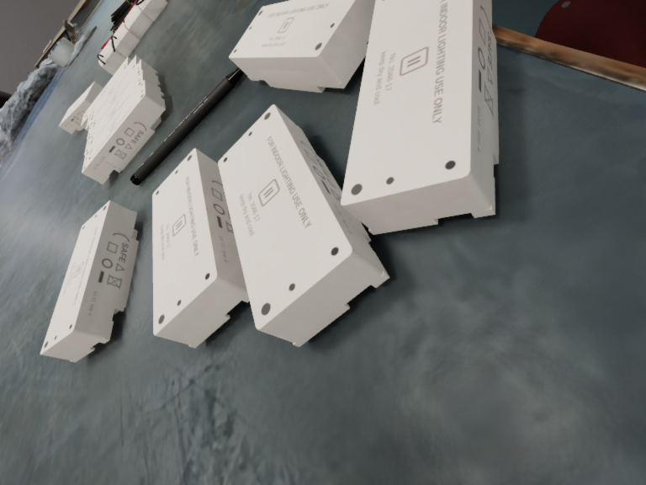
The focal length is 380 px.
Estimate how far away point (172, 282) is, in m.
0.151
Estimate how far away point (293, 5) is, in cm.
19.7
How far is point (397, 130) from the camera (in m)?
0.108
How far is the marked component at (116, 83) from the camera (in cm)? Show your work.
Physical size ≈ 9.9 cm
Endpoints: (85, 126), (137, 56)
Size in pixels = √((137 − 85)² + (126 − 56)²) = 87 px
Depth = focal length × physical size ÷ size in pixels = 380 × 9.9 ÷ 87 = 43.2 cm
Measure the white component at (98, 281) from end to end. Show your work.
Physical size ≈ 10.0 cm
Endpoints: (72, 362), (122, 207)
Size in pixels = √((122 − 72)² + (362 − 207)²) = 163 px
